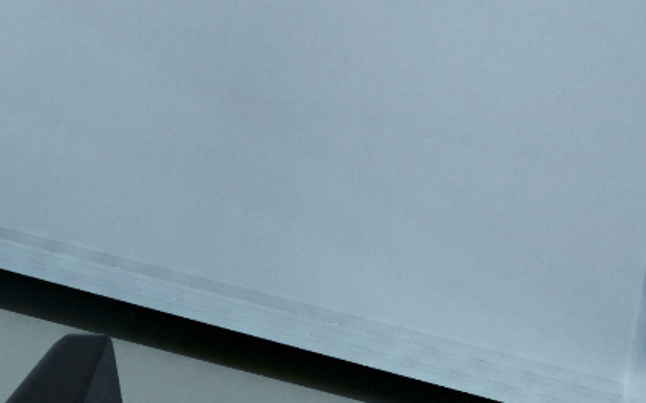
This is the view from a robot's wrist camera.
i need the depth for the spot at pixel x=603, y=125 25.8 cm
Determine whether the spot at pixel x=520, y=315 or the spot at pixel x=116, y=264 is closer to the camera. The spot at pixel x=520, y=315
how much deeper in the frame is the spot at pixel x=6, y=201 than the spot at pixel x=495, y=118 5.1 cm
For this image, determine the depth of the spot at pixel x=598, y=124. 25.9 cm
